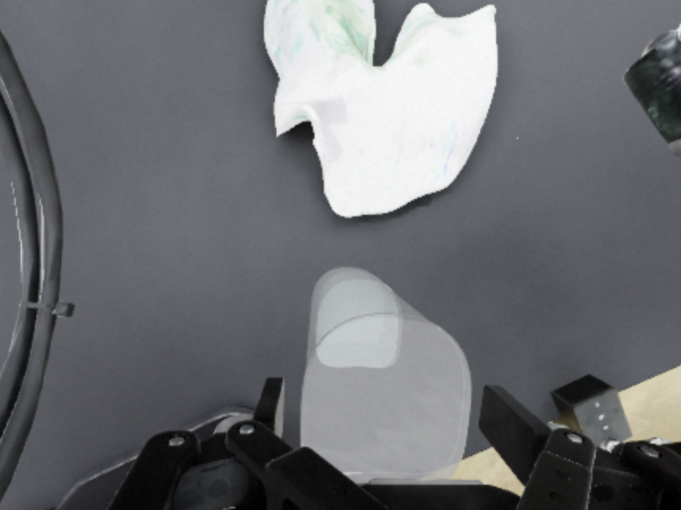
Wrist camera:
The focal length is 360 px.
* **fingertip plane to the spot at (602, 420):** 163 mm
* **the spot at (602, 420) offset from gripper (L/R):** right by 259 mm
